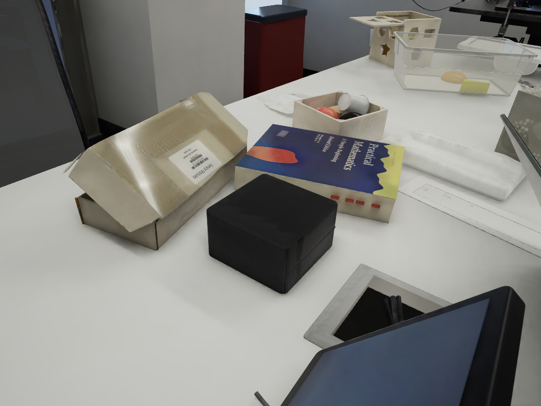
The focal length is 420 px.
The depth of the wooden shape sorter cube at [428, 26] exceeds that of the clear container at [446, 58] by 206 mm.
The distance from the camera to the small black box at [266, 237] is 450 mm.
The small black box at [266, 237] lies at a distance from the clear container at [446, 58] of about 855 mm.
